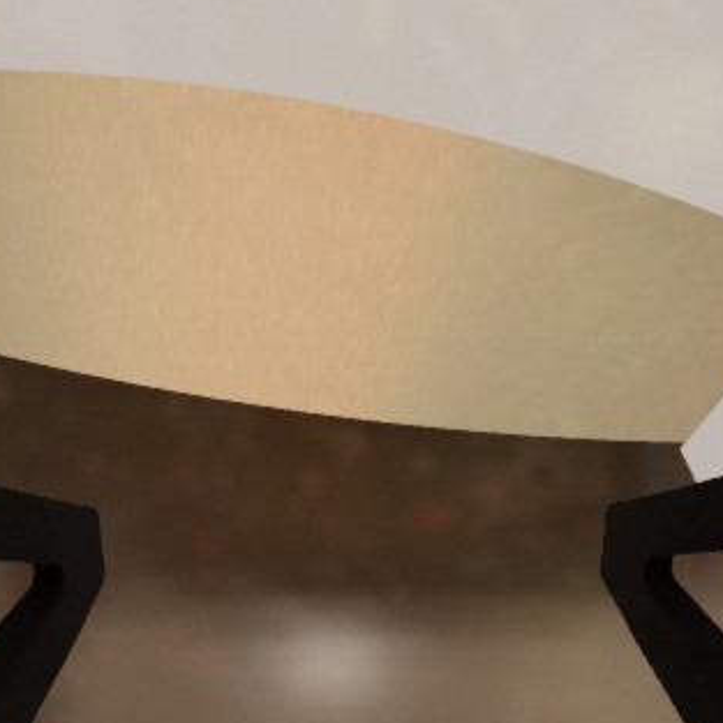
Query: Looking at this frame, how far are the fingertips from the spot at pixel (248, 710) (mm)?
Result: 392
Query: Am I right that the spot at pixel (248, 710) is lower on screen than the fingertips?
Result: yes
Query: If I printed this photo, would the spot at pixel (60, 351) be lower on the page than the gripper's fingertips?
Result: no
